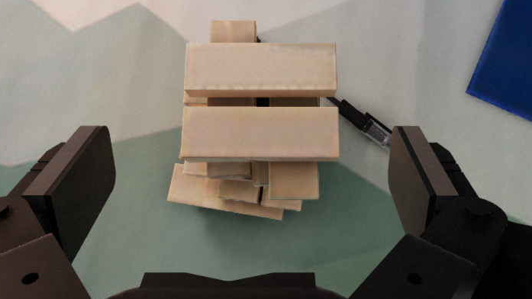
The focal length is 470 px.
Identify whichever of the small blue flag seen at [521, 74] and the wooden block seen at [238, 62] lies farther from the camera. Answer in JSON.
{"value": "small blue flag"}

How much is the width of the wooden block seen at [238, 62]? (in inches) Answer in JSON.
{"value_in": 1.1}

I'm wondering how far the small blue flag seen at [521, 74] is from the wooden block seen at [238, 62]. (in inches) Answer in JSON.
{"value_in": 9.3}

